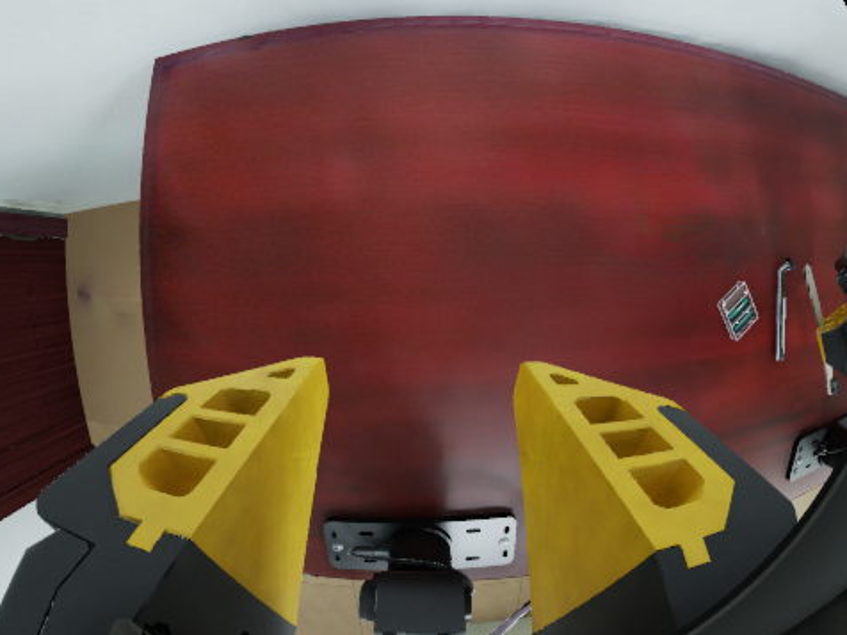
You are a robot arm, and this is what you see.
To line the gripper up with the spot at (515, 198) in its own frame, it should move 86 millimeters to the right and 58 millimeters down.
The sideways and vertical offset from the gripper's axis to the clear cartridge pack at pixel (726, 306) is 338 millimeters to the right and 142 millimeters down.
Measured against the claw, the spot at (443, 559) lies right.
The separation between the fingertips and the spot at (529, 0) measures 400 millimeters.
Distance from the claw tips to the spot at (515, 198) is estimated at 292 millimeters.
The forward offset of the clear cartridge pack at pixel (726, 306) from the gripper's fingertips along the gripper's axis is 218 millimeters.
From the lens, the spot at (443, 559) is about 312 millimeters away.
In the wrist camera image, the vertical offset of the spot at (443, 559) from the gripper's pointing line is 319 millimeters down.
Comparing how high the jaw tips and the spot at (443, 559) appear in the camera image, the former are higher.
